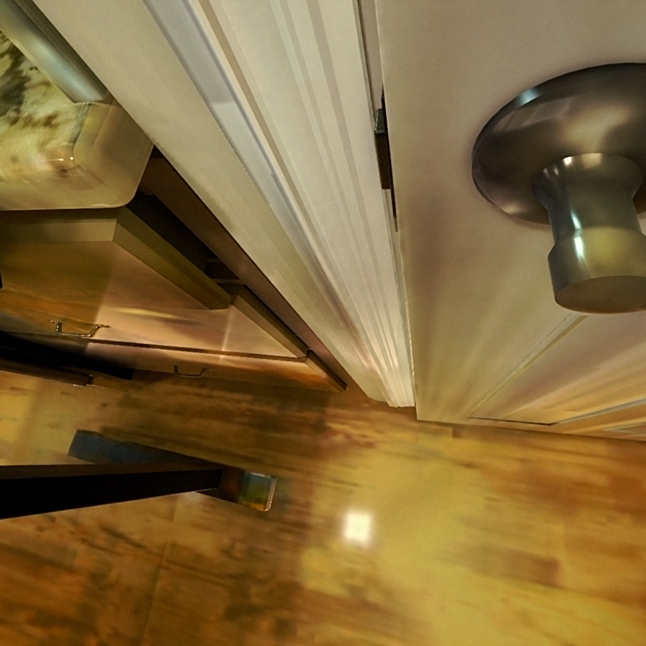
Input: If you measured from the camera, would the point at 336,23 or the point at 234,241 be closer? Answer in a sentence.
Output: Weighing the point at 336,23 against the point at 234,241 for camera distance, the nearer is the point at 336,23.
Input: How far back from the lens is the point at 207,296? Answer in a sentence.
Output: From where the picture was taken, the point at 207,296 is about 31.1 cm away.
Input: Please compute the straight-line distance between the point at 417,436 and the point at 450,110. Answer in a sentence.
Output: Between the point at 417,436 and the point at 450,110, the distance is 91.7 cm.
Input: Can you tell how far the point at 417,436 is from the camera? Answer in a sentence.
Output: The range from the camera to the point at 417,436 is 92.0 cm.
Input: Depth of the point at 450,110 from the viewer? Answer in a sentence.
Output: The distance from the camera to the point at 450,110 is 9.8 cm.
Input: Let me know the depth of the point at 493,252. Answer in a sentence.
Output: The distance from the camera to the point at 493,252 is 16.1 cm.
Input: camera to the point at 170,379 distance pls
Answer in a sentence.
Output: The point at 170,379 lies at roughly 115.9 cm from the camera.
